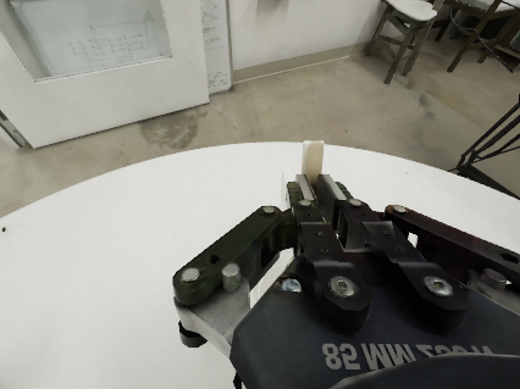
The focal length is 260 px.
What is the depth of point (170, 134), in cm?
136.9
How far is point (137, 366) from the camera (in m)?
0.19
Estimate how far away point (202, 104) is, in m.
1.55
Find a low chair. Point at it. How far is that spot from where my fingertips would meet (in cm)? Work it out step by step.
Where the fingertips would meet: at (311, 189), depth ≈ 17.0 cm
Low chair: at (407, 12), depth ≈ 158.0 cm
Forward = object depth - fingertip depth = 158.0 - 17.0 = 141.0 cm
Right of the fingertips ≈ 89.8 cm
Down from the fingertips ≈ -93.0 cm
Total distance = sqrt(forward^2 + right^2 + down^2) = sqrt(141.0^2 + 89.8^2 + (-93.0)^2) = 191.3 cm
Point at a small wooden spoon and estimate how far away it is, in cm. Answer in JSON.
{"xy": [309, 168], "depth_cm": 16.3}
